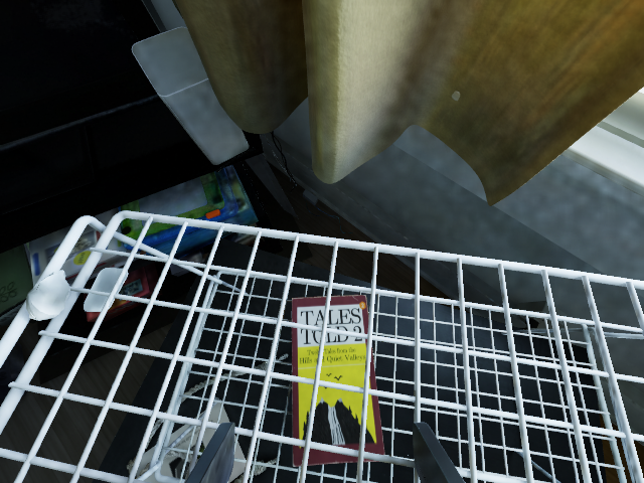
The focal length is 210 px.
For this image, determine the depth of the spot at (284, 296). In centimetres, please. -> ~13.1 centimetres.
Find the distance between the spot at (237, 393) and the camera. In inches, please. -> ~17.2 inches.
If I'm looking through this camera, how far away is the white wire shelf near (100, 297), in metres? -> ~0.135 metres.
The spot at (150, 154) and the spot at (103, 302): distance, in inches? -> ~21.7 inches.
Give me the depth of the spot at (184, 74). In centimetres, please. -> ~35.7 centimetres.
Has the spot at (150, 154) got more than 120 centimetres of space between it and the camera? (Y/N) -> N.
